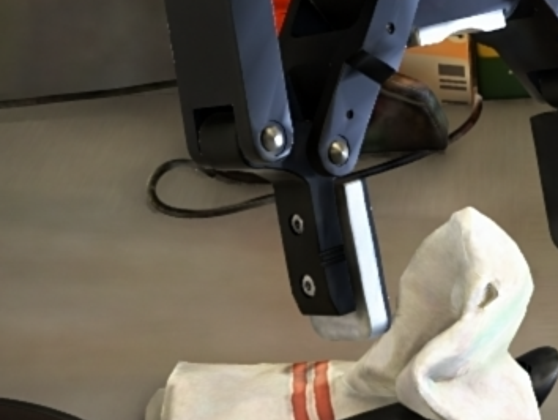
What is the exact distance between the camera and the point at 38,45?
1.463 metres

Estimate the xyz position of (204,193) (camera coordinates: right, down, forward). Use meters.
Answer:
(-0.053, -0.012, 1.289)

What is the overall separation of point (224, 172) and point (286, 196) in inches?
34.87

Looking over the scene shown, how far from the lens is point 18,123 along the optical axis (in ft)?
4.742

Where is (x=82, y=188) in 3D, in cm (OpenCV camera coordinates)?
(-14.2, -1.6, 131.8)

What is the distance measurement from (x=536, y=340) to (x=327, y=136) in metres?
0.674

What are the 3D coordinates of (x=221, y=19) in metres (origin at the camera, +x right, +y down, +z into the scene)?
(-0.012, -0.041, 0.390)

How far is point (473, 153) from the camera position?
51.25 inches

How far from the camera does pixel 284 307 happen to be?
1.124 m

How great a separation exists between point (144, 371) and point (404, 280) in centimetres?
26.1

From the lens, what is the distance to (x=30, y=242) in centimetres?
124.6

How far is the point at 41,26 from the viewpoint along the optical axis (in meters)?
1.456

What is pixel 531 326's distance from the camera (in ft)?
3.513

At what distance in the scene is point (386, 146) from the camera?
1.304 m

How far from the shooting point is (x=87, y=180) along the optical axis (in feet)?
4.364
